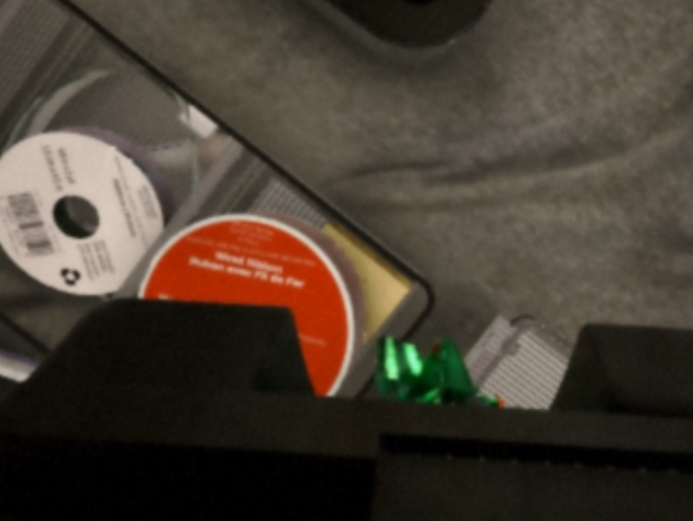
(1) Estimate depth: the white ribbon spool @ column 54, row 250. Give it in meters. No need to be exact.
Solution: 0.28 meters
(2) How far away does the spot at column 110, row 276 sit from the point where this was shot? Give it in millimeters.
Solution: 284 millimeters
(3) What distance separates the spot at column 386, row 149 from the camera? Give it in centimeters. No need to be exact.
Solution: 28 centimeters
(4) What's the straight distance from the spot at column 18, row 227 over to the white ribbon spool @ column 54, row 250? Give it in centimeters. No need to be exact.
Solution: 2 centimeters
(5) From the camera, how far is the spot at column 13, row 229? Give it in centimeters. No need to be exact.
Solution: 28 centimeters
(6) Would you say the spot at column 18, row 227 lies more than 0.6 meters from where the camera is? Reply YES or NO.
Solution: NO
